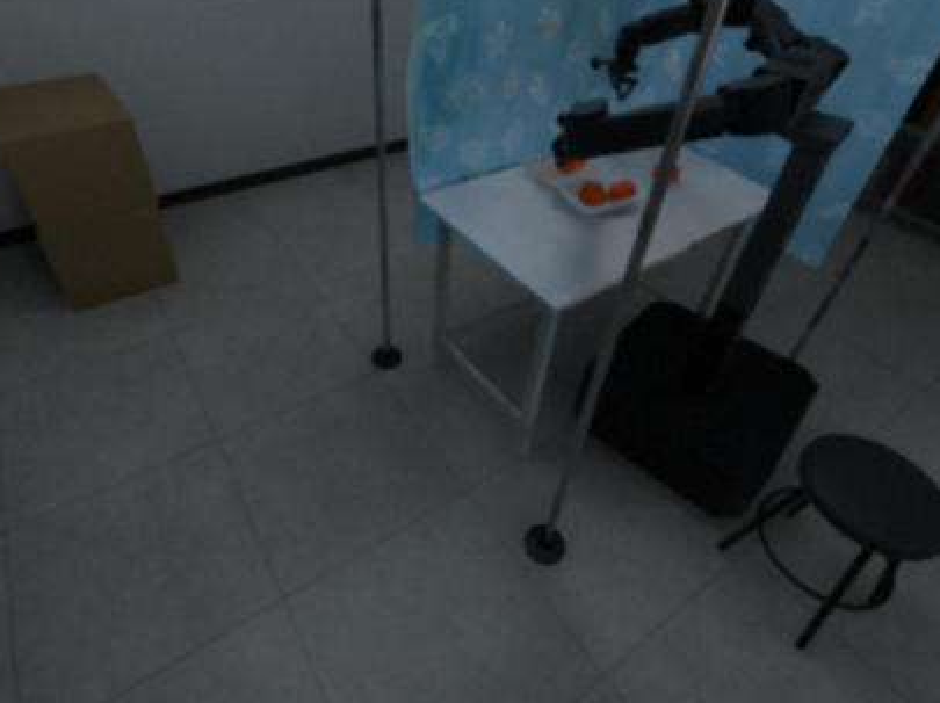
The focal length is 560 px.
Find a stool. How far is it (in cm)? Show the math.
Pixel: (878, 476)
Opposite edges: (784, 575), (916, 464)
Size in pixels = √((916 - 784)² + (575 - 464)²) = 172 px
True size ≈ 42.1 cm
Depth = focal length × true size / size in pixels = 560 × 42.1 / 172 = 137.1 cm
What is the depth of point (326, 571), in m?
1.576
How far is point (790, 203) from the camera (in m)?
1.391
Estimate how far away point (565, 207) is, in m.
1.727
